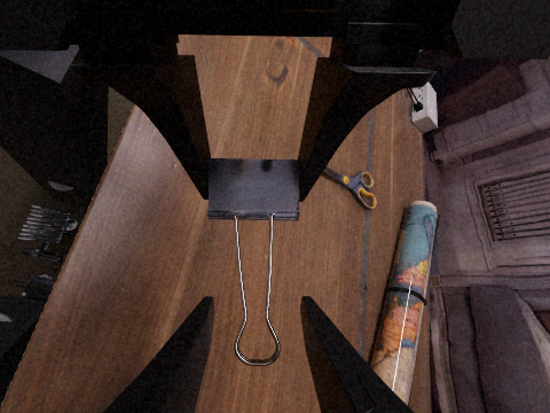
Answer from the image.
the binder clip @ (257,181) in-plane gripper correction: 0.0 cm left, 4.8 cm up.
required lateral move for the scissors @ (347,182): Right.
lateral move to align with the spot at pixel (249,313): 1.1 cm left.
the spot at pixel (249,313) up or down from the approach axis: Down.
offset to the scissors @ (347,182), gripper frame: 18.0 cm right, 5.6 cm down, 35.4 cm forward.
